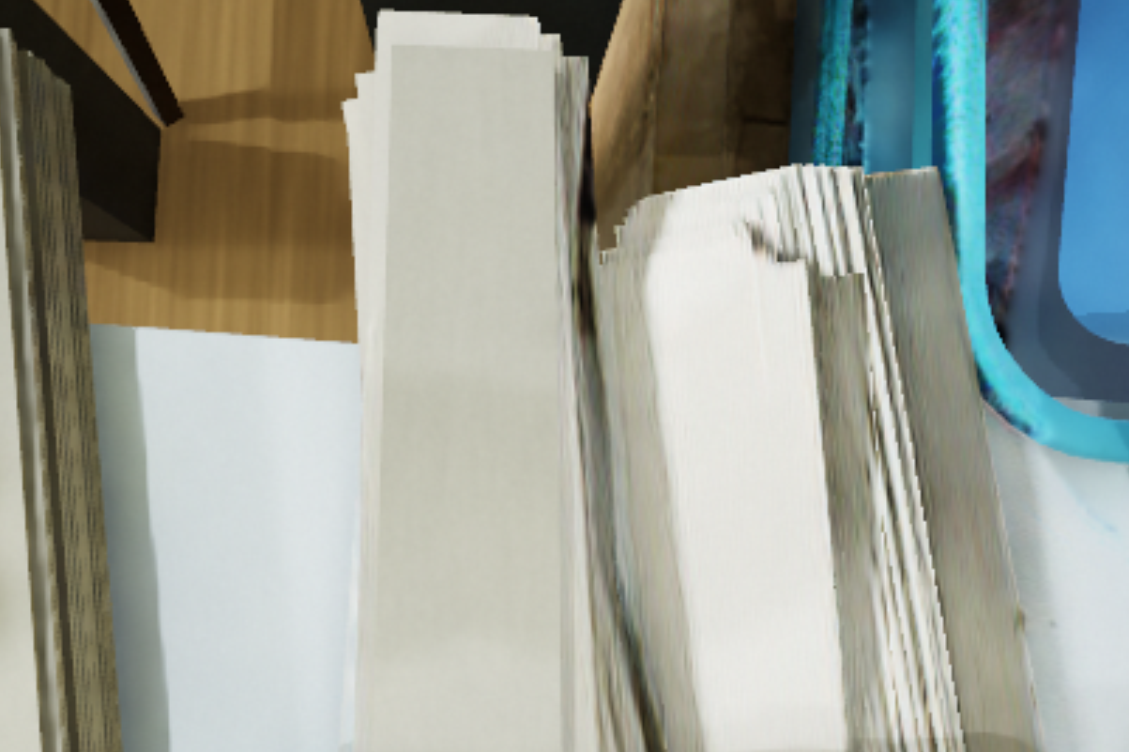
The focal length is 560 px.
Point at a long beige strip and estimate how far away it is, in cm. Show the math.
Position in the image: (496, 508)
Edges: (377, 567), (559, 567)
Apparent size = 559 − 377 = 182 px
Real size ≈ 4.5 cm
Depth = focal length × real size / apparent size = 560 × 4.5 / 182 = 13.8 cm
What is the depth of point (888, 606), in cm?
15.9
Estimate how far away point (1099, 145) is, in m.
0.16
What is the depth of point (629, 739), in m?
0.15
